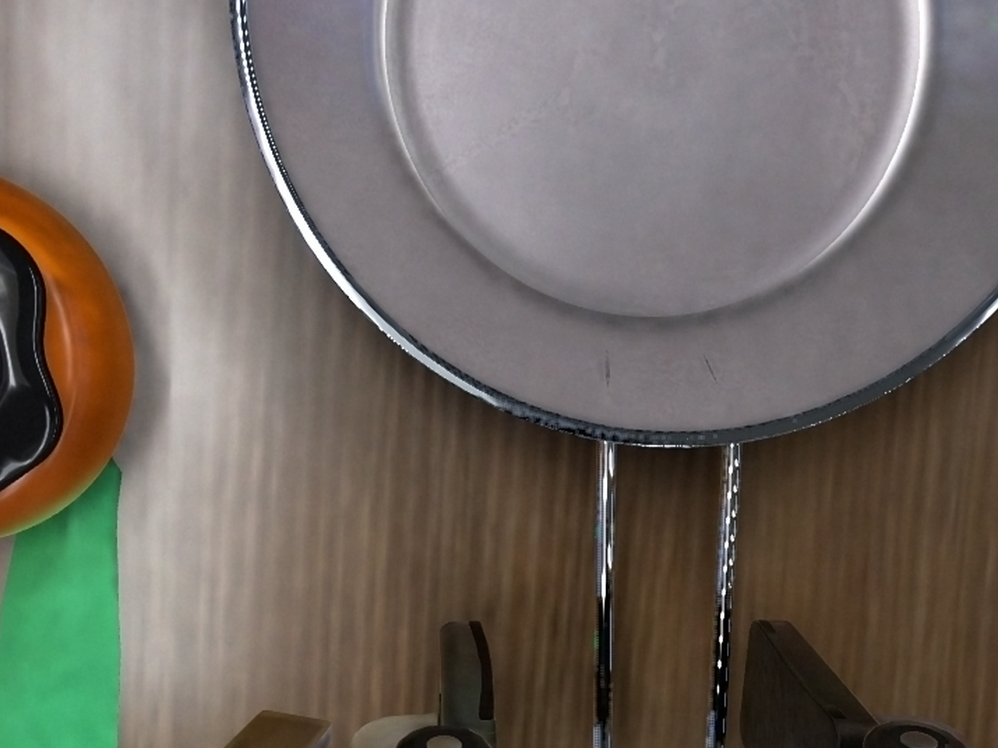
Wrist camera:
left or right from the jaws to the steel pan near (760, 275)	right
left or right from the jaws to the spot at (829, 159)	right
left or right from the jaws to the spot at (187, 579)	left
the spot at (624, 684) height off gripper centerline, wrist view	down 1.2 cm
